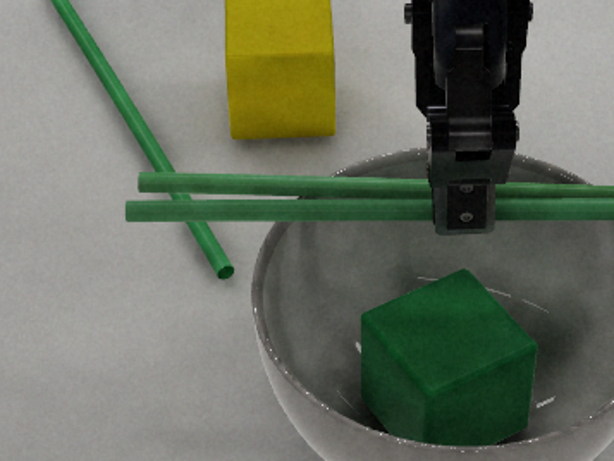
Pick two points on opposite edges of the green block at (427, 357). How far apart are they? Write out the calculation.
Actual size ~ 6.8 cm
Opposite edges: (361, 357), (536, 357)
Apparent size = 536 - 361 = 175 px
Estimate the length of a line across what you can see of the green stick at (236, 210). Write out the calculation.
Actual size ~ 11.1 cm
Opposite edges: (125, 210), (431, 210)
Apparent size = 431 - 125 = 306 px
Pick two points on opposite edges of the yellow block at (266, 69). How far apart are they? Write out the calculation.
Actual size ~ 5.0 cm
Opposite edges: (225, 69), (335, 69)
Apparent size = 335 - 225 = 110 px
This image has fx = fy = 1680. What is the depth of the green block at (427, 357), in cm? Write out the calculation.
Depth = focal length * actual size / apparent size = 1680 * 6.8 / 175 = 65.3 cm
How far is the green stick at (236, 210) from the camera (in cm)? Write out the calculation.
Depth = focal length * actual size / apparent size = 1680 * 11.1 / 306 = 60.9 cm
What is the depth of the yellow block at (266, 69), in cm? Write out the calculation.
Depth = focal length * actual size / apparent size = 1680 * 5.0 / 110 = 76.4 cm
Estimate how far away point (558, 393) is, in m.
0.67
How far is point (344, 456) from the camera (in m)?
0.59
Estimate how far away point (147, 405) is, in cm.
68.7
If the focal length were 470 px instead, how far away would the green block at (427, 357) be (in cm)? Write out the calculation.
Depth = focal length * actual size / apparent size = 470 * 6.8 / 175 = 18.3 cm
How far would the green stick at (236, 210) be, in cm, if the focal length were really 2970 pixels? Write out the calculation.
Depth = focal length * actual size / apparent size = 2970 * 11.1 / 306 = 107.7 cm
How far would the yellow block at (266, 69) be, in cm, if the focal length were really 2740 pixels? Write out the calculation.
Depth = focal length * actual size / apparent size = 2740 * 5.0 / 110 = 124.5 cm
